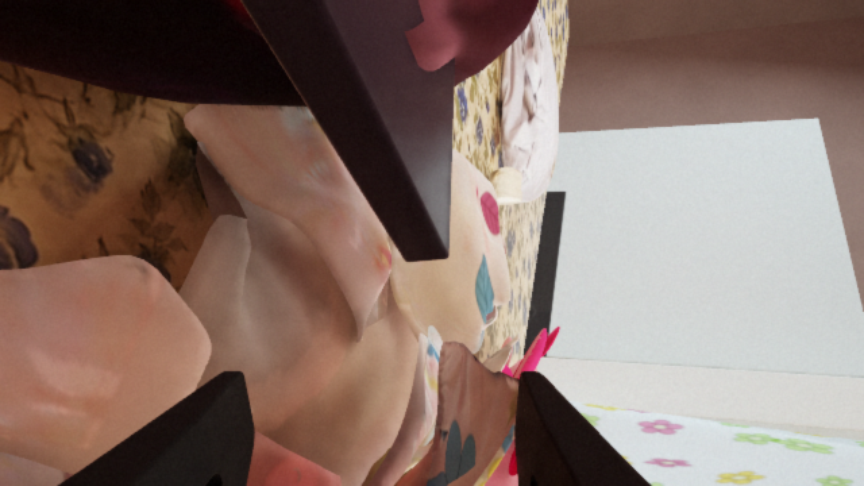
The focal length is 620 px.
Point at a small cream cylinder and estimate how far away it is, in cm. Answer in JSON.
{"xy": [502, 181], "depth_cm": 57.0}
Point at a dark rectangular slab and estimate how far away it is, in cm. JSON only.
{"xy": [412, 147], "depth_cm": 13.3}
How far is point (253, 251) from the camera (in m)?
0.206
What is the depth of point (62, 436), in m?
0.111
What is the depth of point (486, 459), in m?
0.143
